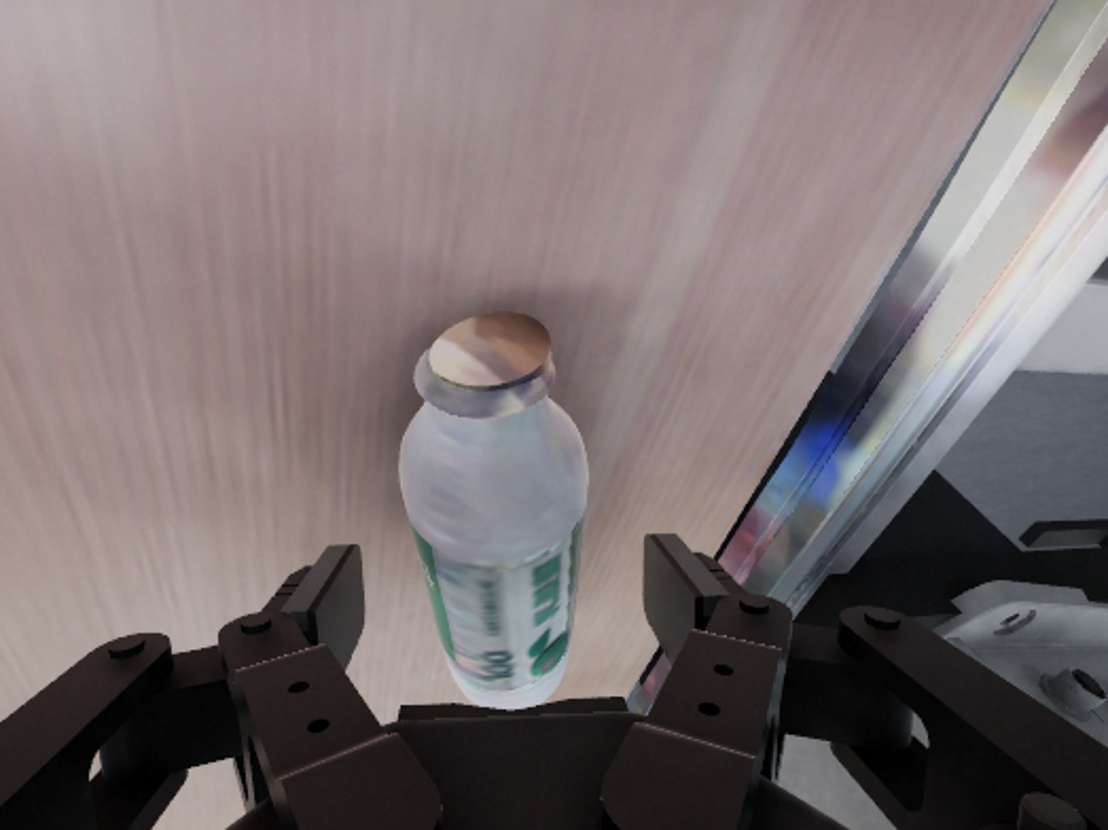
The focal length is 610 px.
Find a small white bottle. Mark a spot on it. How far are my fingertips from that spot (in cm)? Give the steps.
Where the fingertips would meet: pixel (503, 576), depth ≈ 15.1 cm
Small white bottle: pixel (520, 557), depth ≈ 12.5 cm
Forward = object depth - fingertip depth = 12.5 - 15.1 = -2.6 cm
Right of the fingertips ≈ 0.3 cm
Down from the fingertips ≈ -1.0 cm
Straight-line distance = √(forward² + right² + down²) = √((-2.6)² + 0.3² + (-1.0)²) = 2.8 cm
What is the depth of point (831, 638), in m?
0.105
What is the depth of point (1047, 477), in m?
1.549
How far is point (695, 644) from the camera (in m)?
0.085
